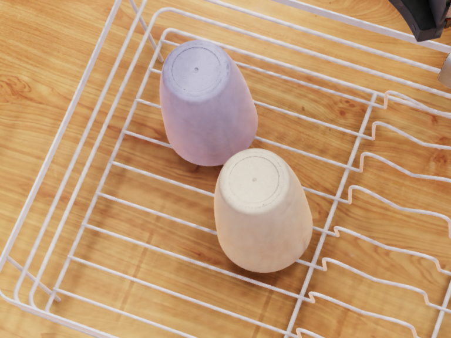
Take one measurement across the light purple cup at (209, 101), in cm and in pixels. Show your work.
Actual size ≈ 7.2 cm
Endpoints: (162, 117), (248, 88)
Apparent size = sqrt((248 - 162)^2 + (117 - 88)^2) = 91 px
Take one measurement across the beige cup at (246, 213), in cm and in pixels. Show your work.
Actual size ≈ 7.2 cm
Endpoints: (215, 221), (306, 199)
Apparent size = sqrt((306 - 215)^2 + (221 - 199)^2) = 94 px
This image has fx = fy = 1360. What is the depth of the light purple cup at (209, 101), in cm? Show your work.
Depth = focal length * actual size / apparent size = 1360 * 7.2 / 91 = 107.6 cm
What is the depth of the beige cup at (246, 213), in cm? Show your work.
Depth = focal length * actual size / apparent size = 1360 * 7.2 / 94 = 104.2 cm
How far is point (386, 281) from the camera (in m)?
1.028
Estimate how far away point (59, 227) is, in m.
1.090
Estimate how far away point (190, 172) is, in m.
1.158
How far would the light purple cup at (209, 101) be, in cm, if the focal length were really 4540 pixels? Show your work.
Depth = focal length * actual size / apparent size = 4540 * 7.2 / 91 = 359.2 cm
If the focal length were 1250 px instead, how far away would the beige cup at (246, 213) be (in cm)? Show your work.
Depth = focal length * actual size / apparent size = 1250 * 7.2 / 94 = 95.7 cm
